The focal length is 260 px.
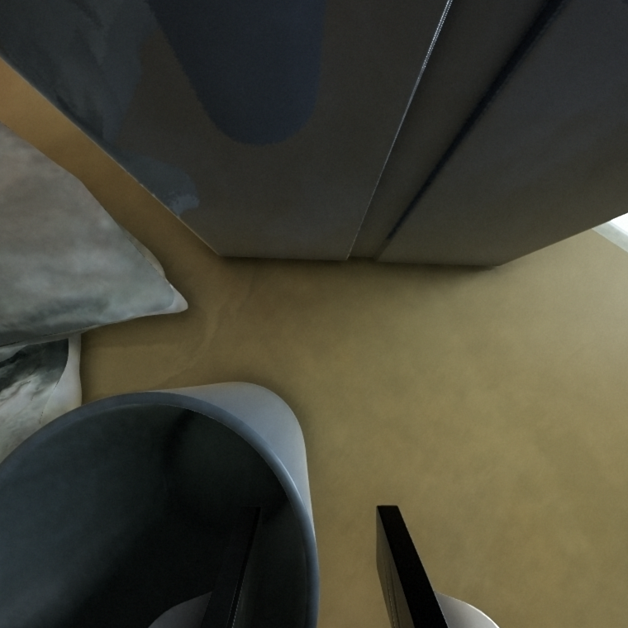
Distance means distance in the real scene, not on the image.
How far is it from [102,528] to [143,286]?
9.9cm

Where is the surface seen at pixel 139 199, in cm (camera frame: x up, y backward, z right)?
(7.7, -17.3, -11.7)

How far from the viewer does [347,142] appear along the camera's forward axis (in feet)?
0.231

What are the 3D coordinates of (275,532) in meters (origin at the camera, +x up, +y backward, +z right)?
(-0.099, -0.118, -0.018)

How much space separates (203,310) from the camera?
0.161m

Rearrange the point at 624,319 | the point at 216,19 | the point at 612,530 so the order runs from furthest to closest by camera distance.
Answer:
the point at 624,319 → the point at 612,530 → the point at 216,19

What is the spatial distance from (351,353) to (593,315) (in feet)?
0.509

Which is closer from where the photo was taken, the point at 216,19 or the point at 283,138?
the point at 216,19

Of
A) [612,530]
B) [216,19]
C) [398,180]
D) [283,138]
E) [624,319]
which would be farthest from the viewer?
[624,319]

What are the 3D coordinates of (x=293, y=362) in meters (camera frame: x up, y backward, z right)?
(-0.029, -0.156, -0.012)

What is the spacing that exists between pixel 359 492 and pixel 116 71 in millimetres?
188

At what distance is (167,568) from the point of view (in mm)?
107

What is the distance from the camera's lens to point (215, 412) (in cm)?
6.6

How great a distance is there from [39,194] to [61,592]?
0.489ft

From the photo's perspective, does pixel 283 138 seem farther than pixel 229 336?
No

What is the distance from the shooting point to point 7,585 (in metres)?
0.070

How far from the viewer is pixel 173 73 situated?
5.4 centimetres

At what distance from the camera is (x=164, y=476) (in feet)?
0.445

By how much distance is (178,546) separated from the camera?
4.63 inches

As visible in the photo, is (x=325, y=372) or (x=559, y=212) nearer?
(x=559, y=212)

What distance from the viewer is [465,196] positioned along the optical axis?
93mm

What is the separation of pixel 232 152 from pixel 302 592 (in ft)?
0.396

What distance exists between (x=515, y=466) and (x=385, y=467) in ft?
0.243
